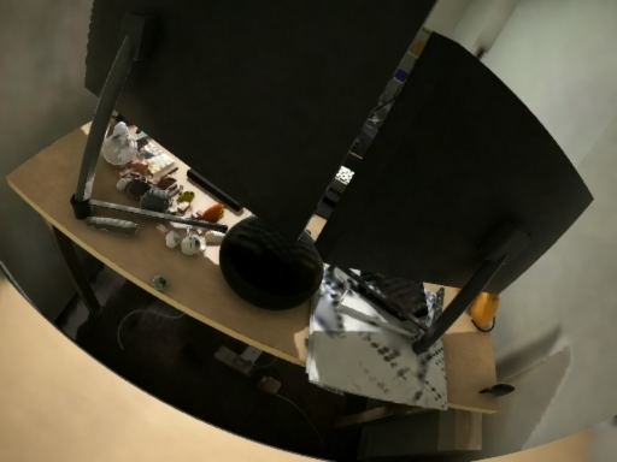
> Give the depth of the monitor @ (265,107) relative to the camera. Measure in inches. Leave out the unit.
11.2
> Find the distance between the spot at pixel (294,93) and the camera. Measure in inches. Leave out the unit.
10.5
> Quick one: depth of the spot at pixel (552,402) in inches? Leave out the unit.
15.0
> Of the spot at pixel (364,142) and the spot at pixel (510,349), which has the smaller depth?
spot at pixel (510,349)
